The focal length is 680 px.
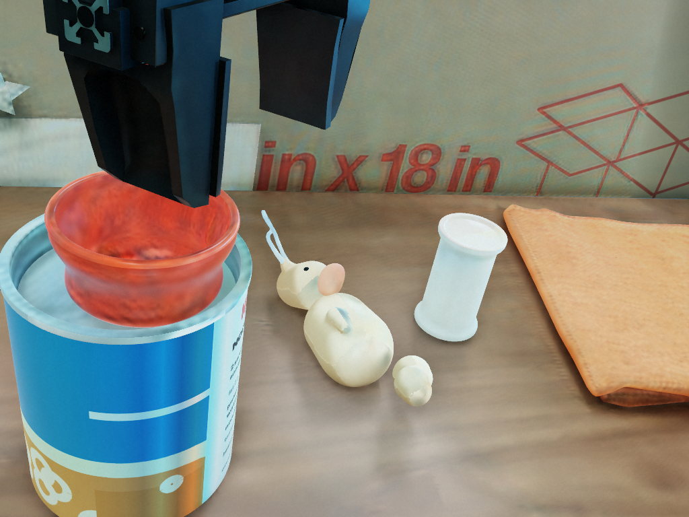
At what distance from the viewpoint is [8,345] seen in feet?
0.842

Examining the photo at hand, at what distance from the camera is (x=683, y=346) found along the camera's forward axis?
12.29 inches

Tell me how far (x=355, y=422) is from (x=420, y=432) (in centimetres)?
2.5

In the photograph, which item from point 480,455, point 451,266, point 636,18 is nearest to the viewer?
point 480,455

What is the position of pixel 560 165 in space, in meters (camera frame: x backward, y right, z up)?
(-0.431, 0.138, 0.059)

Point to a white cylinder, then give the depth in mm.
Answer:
(471, 255), 275 mm

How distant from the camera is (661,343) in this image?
311 mm

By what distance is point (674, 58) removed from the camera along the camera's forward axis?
0.405 meters

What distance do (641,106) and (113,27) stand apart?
38.1 cm

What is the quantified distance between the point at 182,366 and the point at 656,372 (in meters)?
0.212

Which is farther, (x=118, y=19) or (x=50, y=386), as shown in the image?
(x=50, y=386)

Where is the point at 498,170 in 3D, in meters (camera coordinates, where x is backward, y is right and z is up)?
(-0.422, 0.096, 0.055)

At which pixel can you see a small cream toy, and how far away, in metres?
[348, 340], 0.252 metres

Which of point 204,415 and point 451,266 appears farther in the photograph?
point 451,266

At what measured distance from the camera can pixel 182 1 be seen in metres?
0.119

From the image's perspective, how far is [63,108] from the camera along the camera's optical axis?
1.100 ft

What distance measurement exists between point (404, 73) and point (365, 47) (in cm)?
2.8

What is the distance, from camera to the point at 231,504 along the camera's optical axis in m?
0.216

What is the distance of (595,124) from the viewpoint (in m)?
0.419
